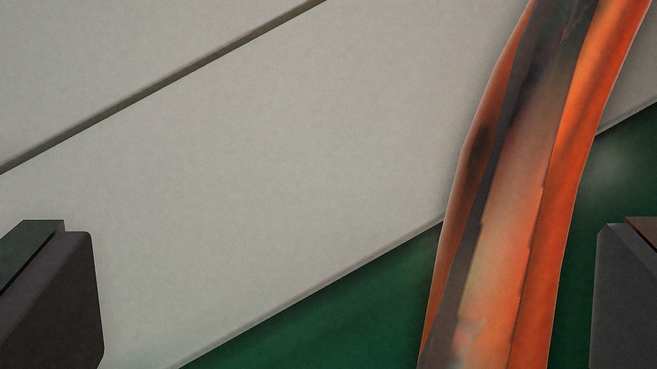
depth reading for point x=486, y=125	9.9cm
depth reading for point x=541, y=77	9.6cm
depth reading for point x=587, y=66	9.7cm
sideways and up-down TCP shift to point x=587, y=66	Right: 3.2cm, up: 1.8cm
point x=541, y=77 offset left or right of the fingertips	Right: 2.5cm
vertical end effector jog to point x=541, y=77 in wrist frame	Up: 1.7cm
point x=486, y=125 horizontal side vs hand	Right
